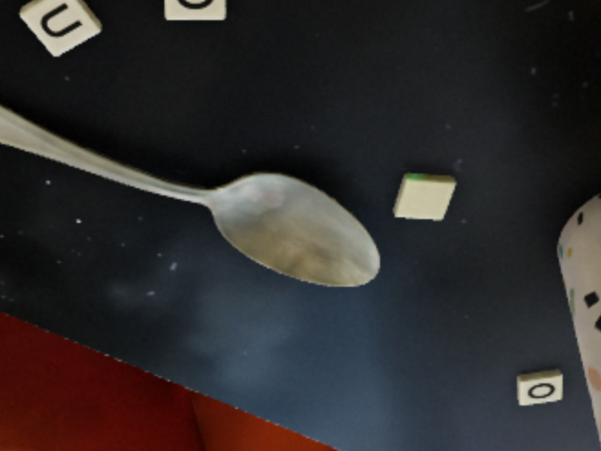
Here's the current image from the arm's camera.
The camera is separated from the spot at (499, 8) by 301 millimeters.
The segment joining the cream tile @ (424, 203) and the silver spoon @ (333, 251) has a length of 37 millimeters.
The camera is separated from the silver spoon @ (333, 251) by 351 millimeters.
